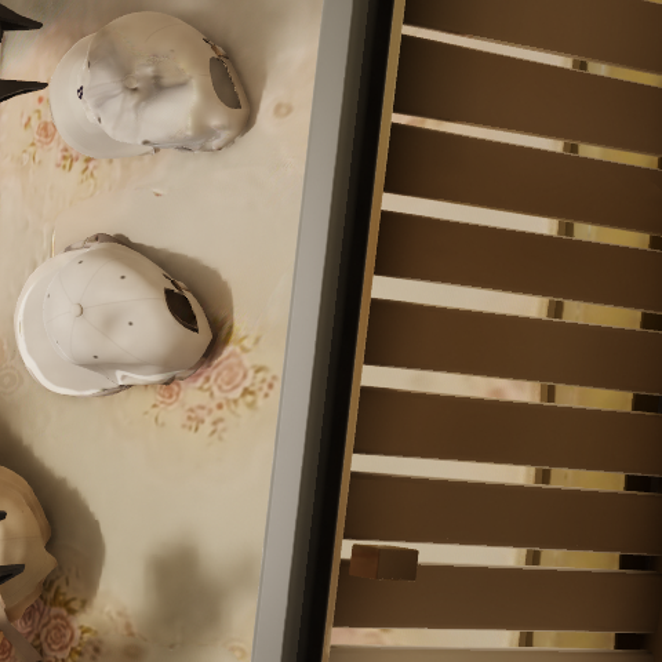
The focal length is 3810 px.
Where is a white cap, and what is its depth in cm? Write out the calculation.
Pixel: (59, 311)
Opposite edges: (98, 244), (121, 384)
Apparent size = sqrt((121 - 98)**2 + (384 - 244)**2) = 142 px
True size ~ 16.6 cm
Distance = focal length * true size / apparent size = 3810 * 16.6 / 142 = 445.4 cm
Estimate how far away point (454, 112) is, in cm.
366.4
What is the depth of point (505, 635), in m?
4.027
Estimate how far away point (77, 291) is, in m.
4.306
